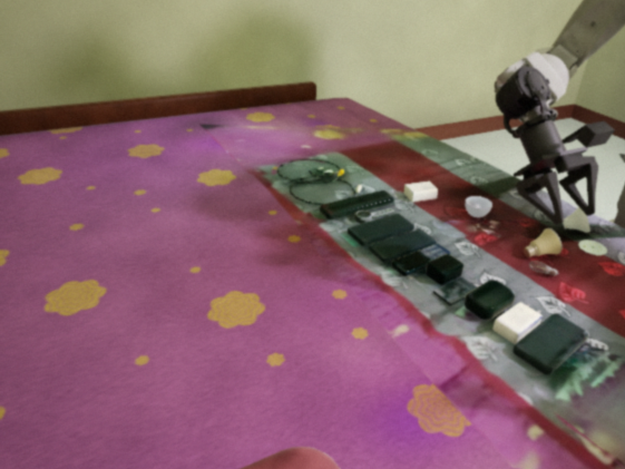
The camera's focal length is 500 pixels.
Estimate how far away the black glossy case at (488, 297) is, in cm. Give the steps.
True span: about 5.8 cm
Edge pixels: (480, 285), (498, 313)
Span in pixels = sqrt((498 - 480)^2 + (313 - 285)^2) = 33 px
Depth = focal length * true span / span in pixels = 500 * 5.8 / 33 = 87.9 cm
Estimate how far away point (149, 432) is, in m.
0.616
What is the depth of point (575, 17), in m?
1.142
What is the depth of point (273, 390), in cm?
68.2
